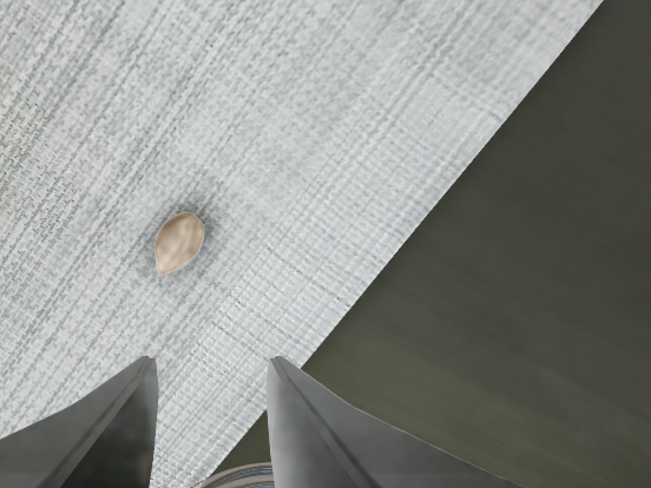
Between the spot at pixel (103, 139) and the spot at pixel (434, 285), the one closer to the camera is the spot at pixel (103, 139).
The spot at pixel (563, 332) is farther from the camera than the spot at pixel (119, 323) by 0.032 m.
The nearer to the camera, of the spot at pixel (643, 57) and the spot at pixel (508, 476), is the spot at pixel (643, 57).
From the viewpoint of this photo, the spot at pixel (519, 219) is 0.191 m away.
